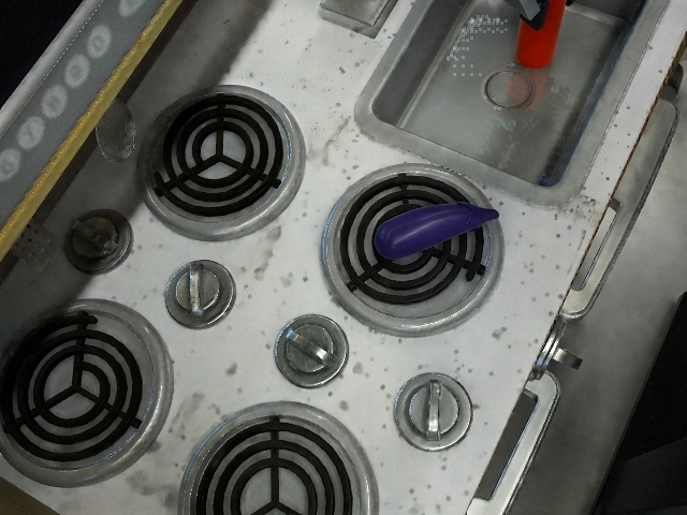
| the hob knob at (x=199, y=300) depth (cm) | 53.8 |
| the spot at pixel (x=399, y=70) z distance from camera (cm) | 62.2 |
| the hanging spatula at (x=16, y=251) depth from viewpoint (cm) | 48.6 |
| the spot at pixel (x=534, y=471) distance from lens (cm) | 102.3 |
